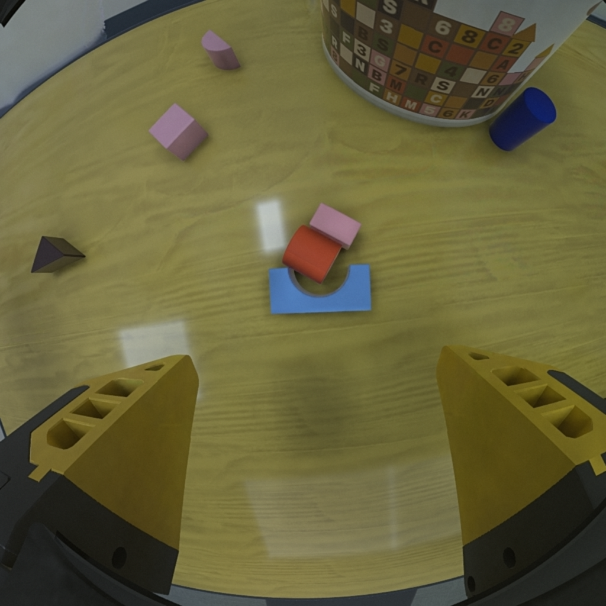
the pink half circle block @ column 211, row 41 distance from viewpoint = 175 millimetres
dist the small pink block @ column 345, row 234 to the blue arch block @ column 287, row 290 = 48 millimetres
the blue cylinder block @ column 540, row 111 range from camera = 130 millimetres
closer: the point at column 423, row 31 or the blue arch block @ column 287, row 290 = the point at column 423, row 31
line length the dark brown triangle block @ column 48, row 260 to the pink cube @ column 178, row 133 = 158 millimetres
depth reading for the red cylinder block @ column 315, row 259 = 182 millimetres
